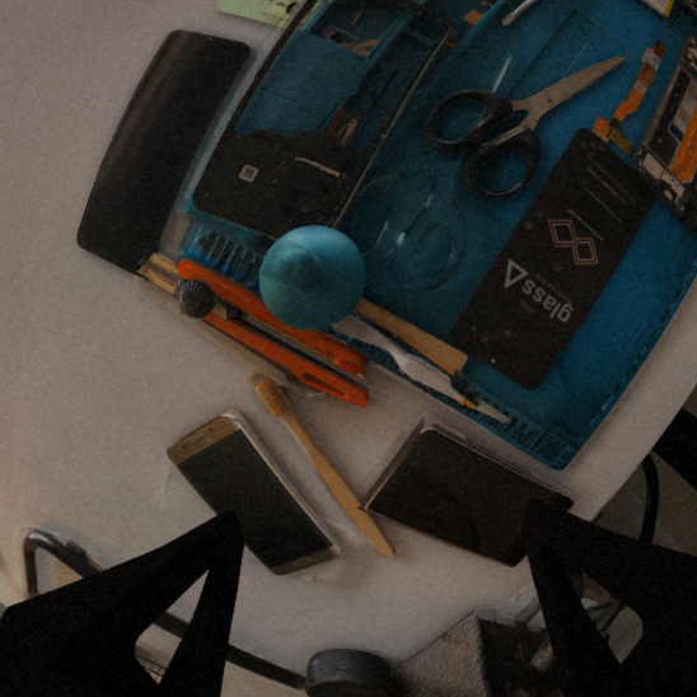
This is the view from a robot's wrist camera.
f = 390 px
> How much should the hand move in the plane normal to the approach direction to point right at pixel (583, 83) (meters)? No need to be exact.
The in-plane displacement from the gripper axis to pixel (583, 83) amounts to 0.13 m right and 0.20 m up.
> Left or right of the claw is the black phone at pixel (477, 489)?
The answer is right.
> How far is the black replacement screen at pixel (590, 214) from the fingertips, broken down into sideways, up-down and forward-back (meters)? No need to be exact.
0.13 m right, 0.11 m up and 0.13 m forward.
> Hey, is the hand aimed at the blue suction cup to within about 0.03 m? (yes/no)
no
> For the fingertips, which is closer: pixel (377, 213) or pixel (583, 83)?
pixel (377, 213)
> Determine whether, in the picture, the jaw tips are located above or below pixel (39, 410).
The jaw tips appear below pixel (39, 410) in the picture.
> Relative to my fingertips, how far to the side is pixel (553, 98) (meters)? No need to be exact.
Just about 0.11 m right.
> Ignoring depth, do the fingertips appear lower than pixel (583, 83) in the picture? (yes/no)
Yes.
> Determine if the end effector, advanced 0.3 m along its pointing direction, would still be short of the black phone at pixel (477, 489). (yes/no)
no
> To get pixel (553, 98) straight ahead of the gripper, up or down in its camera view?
Up, in the image.
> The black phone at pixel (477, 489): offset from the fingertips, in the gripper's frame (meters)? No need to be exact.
It's 0.07 m right, 0.08 m down and 0.12 m forward.
